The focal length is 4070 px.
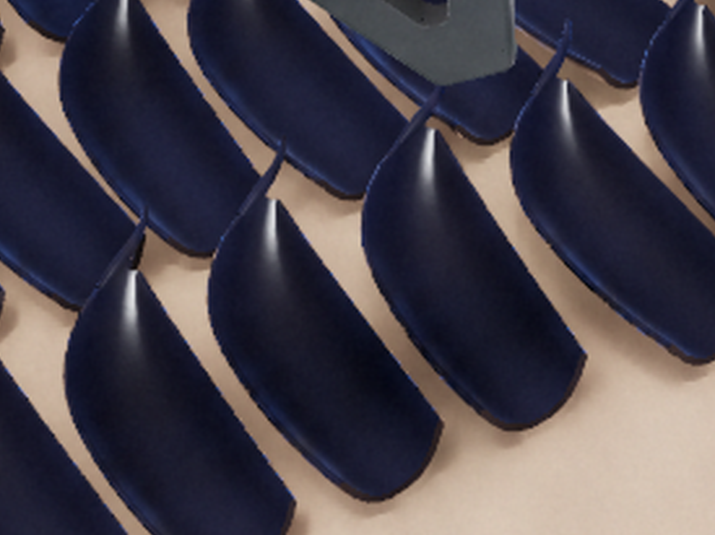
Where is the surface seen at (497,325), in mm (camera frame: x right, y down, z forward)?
(33, 14, 955)

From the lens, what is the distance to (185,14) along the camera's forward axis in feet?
3.497

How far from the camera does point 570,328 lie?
37.57 inches

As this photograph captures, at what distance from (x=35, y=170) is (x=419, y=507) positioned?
0.527ft

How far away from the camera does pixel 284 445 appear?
3.090 ft

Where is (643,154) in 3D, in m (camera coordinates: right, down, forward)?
(0.070, -0.028, 0.995)

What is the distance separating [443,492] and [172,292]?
102 mm

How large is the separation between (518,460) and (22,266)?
14.1 centimetres

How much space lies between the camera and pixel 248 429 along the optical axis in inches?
37.30

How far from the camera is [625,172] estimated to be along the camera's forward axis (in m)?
0.978

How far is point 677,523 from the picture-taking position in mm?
903

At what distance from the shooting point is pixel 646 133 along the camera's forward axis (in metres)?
1.001

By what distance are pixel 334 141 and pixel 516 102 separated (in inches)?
1.83

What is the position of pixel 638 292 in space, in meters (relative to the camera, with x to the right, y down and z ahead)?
(0.066, 0.006, 0.955)

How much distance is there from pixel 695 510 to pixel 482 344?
2.96 inches

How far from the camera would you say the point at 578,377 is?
3.050ft

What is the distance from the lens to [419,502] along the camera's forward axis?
3.021 feet
